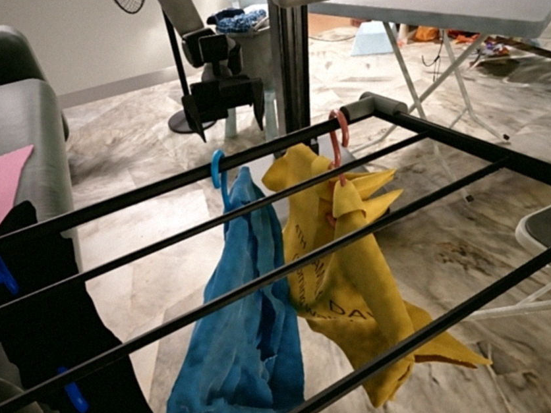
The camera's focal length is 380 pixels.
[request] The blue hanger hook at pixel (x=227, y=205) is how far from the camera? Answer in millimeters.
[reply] ~453mm
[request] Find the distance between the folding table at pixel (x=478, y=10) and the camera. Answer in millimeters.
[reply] ~1070mm
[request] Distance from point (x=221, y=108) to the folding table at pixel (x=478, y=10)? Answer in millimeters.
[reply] ~898mm
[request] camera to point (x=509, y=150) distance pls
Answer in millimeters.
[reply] ~336mm
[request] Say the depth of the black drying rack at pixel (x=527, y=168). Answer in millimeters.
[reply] ~319mm
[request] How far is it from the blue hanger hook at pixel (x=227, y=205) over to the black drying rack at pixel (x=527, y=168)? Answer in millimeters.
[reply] ~305mm
